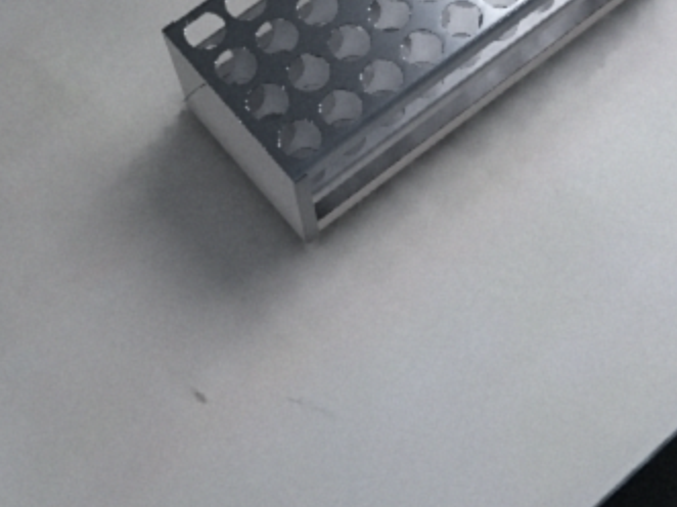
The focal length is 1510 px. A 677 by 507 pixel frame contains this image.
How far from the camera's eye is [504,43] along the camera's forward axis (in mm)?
803

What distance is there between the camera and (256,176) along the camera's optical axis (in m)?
0.822

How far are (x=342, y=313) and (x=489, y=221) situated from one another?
0.315ft

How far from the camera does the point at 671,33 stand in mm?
858

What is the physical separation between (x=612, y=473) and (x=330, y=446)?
148 millimetres

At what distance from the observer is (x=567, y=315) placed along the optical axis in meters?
0.802

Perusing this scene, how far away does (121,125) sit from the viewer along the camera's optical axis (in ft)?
2.818

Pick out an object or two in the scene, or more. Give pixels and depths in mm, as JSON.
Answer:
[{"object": "metal test tube rack", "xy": [467, 41], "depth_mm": 766}]

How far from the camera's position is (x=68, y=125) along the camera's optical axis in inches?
33.89

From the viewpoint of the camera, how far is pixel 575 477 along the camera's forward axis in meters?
0.771

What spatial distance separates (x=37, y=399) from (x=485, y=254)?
251 millimetres

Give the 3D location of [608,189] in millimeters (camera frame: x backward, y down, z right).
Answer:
(-827, -36, 149)

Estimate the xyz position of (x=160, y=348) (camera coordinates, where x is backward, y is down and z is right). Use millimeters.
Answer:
(-811, 51, -95)

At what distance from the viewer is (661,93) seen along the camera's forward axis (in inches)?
33.28
